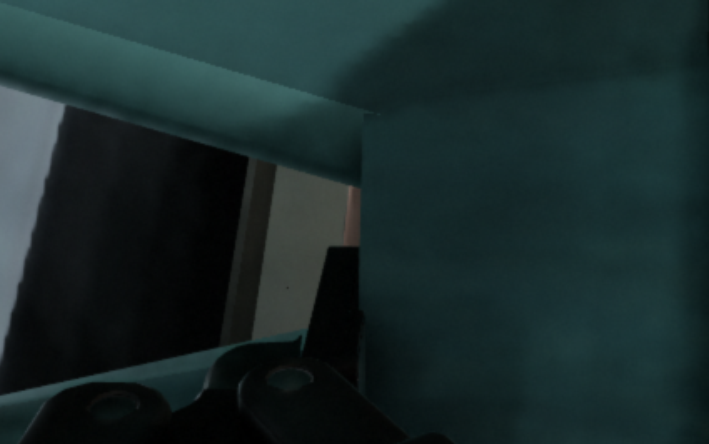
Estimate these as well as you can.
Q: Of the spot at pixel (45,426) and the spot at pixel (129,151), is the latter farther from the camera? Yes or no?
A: Yes
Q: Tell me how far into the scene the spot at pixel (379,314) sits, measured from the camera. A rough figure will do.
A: Approximately 14 centimeters
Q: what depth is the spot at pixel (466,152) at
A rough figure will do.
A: Approximately 14 centimeters
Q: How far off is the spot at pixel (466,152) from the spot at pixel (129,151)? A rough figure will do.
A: Approximately 48 centimeters
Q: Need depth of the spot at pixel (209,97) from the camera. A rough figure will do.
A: Approximately 14 centimeters
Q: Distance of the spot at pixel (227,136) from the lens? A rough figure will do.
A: Approximately 14 centimeters
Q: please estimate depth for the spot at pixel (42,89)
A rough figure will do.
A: Approximately 14 centimeters
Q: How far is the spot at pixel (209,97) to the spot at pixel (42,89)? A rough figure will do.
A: Approximately 2 centimeters
